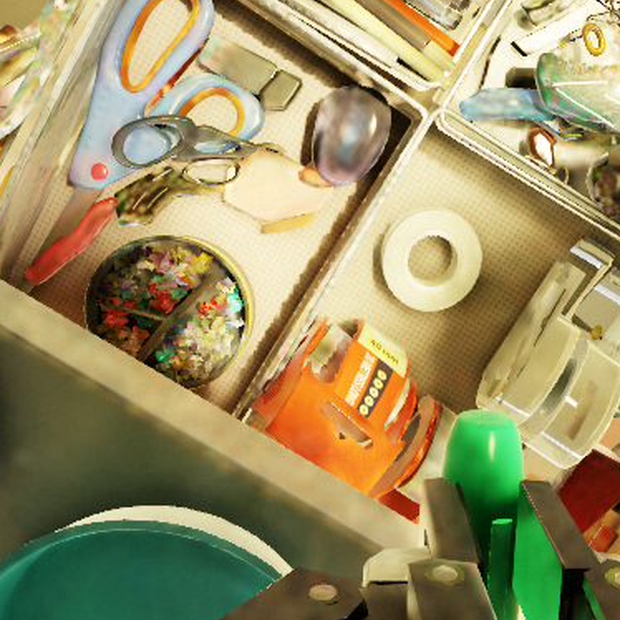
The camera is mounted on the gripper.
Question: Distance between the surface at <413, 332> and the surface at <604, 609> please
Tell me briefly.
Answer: Somewhere around 33.8 cm.

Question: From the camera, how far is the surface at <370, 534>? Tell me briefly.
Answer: 26.1 cm or so.

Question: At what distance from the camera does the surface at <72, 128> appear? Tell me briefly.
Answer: About 42.5 cm.

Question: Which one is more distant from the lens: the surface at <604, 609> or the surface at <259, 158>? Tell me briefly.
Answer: the surface at <259, 158>

